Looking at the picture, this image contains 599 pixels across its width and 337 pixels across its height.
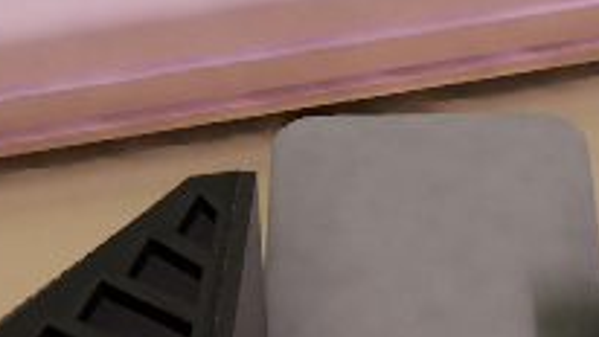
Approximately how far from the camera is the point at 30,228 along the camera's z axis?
19.5cm

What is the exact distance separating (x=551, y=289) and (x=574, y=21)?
0.07 metres

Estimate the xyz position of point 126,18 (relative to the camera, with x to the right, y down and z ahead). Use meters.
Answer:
(-0.018, -0.015, 0.181)

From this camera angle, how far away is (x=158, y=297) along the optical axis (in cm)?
10.4

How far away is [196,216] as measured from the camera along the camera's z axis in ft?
0.37

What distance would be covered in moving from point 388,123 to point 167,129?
6.1 centimetres

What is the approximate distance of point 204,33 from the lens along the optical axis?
185mm

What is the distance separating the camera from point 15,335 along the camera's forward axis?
4.01 inches

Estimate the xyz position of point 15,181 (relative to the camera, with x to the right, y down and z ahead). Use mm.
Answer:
(-32, 1, 198)

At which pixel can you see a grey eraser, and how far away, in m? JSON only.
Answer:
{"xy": [425, 315], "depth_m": 0.121}

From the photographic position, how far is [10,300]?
0.19m

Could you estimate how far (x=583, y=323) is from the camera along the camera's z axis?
12.0 centimetres

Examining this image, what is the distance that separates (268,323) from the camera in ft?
0.40
